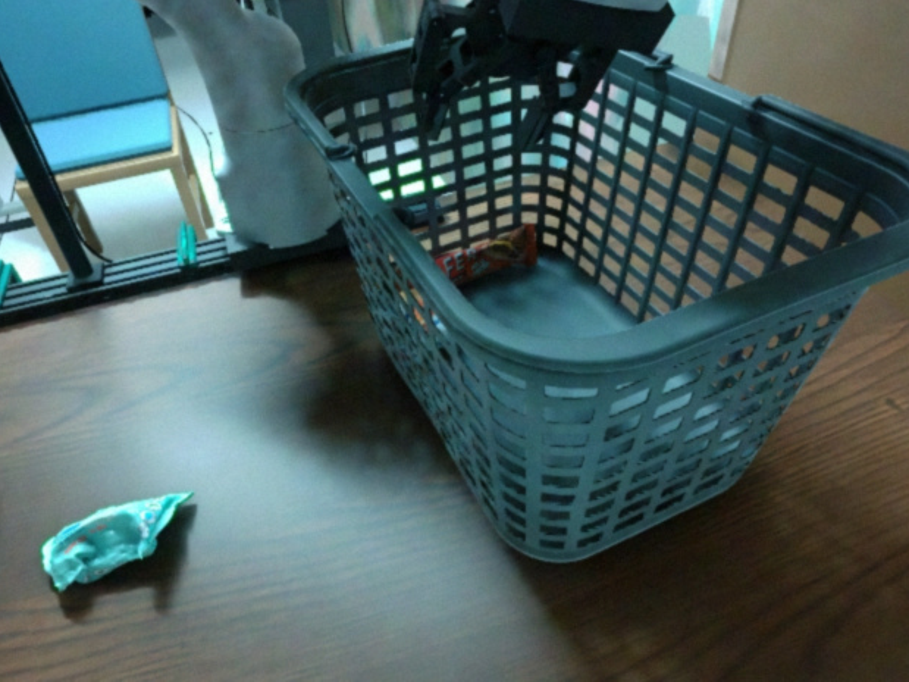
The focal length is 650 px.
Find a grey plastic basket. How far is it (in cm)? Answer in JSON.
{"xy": [560, 459], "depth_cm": 54.6}
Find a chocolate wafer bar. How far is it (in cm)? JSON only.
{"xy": [482, 257], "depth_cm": 72.3}
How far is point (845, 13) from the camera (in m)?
0.682
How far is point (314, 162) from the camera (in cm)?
76.6
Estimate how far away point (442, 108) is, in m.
0.475
